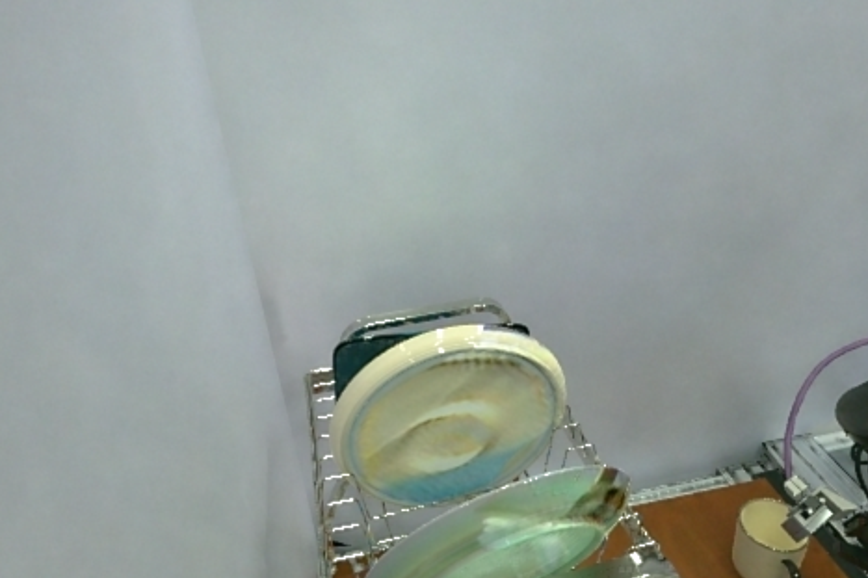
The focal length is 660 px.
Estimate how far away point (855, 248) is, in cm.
97.7
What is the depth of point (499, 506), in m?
0.383
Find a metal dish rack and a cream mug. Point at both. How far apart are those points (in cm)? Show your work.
Metal dish rack: pixel (655, 565), depth: about 44.2 cm
Cream mug: pixel (766, 569), depth: about 86.3 cm
Offset in the image plane: about 30.9 cm
Depth offset = 86.3 - 44.2 = 42.1 cm
Distance = sqrt(offset in the image plane^2 + depth offset^2) = sqrt(30.9^2 + 42.1^2) = 52.2 cm
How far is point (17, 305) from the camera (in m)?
0.244
